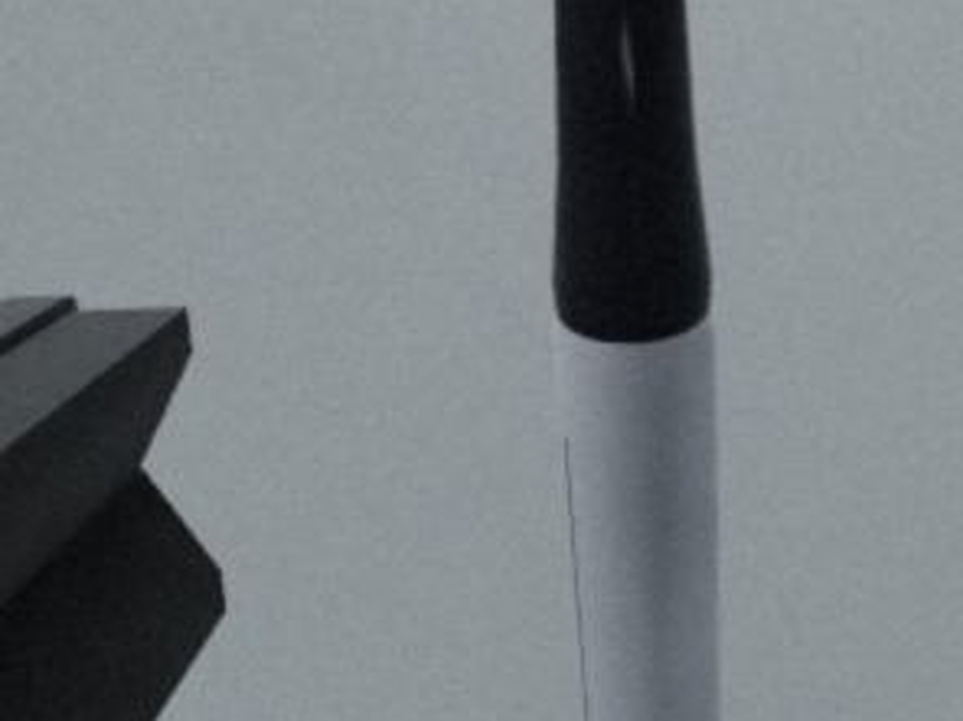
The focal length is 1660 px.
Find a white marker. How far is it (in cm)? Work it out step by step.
Location: (634, 337)
Opposite edges: (568, 531), (717, 522)
Size in pixels = √((717 - 568)² + (531 - 522)²) = 149 px
Physical size ≈ 1.4 cm
Distance from the camera = focal length · physical size / size in pixels = 1660 · 1.4 / 149 = 15.6 cm
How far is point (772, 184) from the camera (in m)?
0.38
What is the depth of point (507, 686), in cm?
42.2
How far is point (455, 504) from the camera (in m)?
0.42
